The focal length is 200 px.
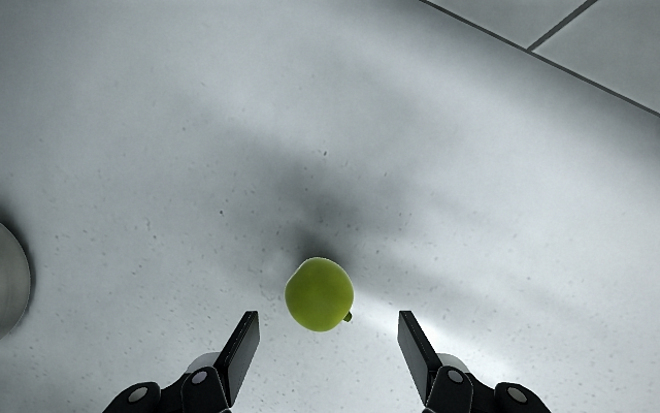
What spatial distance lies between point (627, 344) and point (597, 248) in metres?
0.103

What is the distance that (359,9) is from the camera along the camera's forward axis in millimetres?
205

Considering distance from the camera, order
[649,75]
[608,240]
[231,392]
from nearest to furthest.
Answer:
[231,392], [649,75], [608,240]

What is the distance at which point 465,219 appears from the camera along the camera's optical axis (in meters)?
0.207

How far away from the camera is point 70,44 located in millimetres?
209

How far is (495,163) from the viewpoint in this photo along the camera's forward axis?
0.206m

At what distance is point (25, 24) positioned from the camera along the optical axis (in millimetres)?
209

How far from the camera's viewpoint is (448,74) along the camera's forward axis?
0.205m

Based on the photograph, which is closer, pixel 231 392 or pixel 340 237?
pixel 231 392

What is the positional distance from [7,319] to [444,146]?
46.8cm

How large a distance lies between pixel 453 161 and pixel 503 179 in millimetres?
54

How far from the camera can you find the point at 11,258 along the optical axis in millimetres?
201

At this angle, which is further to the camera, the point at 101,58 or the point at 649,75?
the point at 101,58

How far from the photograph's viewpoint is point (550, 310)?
0.208m

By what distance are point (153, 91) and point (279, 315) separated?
0.869ft

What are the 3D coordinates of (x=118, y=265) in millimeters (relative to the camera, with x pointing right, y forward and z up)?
(-221, 213, -62)

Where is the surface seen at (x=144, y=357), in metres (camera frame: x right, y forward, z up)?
(-0.195, 0.214, -0.159)
